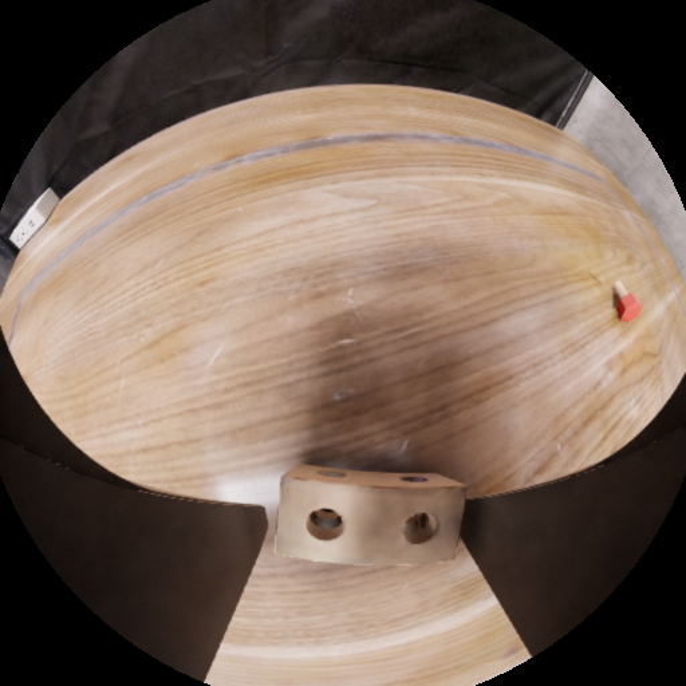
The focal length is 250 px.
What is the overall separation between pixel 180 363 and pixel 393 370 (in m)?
0.107

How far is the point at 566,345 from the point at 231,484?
201 mm

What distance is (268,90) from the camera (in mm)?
265

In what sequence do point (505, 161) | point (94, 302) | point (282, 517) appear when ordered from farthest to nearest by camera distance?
point (505, 161), point (94, 302), point (282, 517)

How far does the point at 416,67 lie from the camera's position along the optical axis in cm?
25.5

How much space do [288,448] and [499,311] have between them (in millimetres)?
129

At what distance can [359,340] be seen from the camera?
116 mm

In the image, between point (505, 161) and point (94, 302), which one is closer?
point (94, 302)

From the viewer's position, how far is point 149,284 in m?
0.129

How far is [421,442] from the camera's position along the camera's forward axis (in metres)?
0.101

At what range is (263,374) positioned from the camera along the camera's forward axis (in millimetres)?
111

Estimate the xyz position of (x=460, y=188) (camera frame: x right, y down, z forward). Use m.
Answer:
(0.093, -0.123, 0.160)

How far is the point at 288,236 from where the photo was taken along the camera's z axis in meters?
0.138

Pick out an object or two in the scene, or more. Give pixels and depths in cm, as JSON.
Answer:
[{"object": "wooden block", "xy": [429, 532], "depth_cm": 6.5}, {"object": "red screw", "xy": [623, 310], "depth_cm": 11.4}]

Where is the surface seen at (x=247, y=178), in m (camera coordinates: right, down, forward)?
(-0.076, -0.130, 0.162)

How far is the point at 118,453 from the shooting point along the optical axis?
0.093 m

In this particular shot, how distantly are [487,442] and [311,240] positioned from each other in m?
0.141

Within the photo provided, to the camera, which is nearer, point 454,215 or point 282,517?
point 282,517
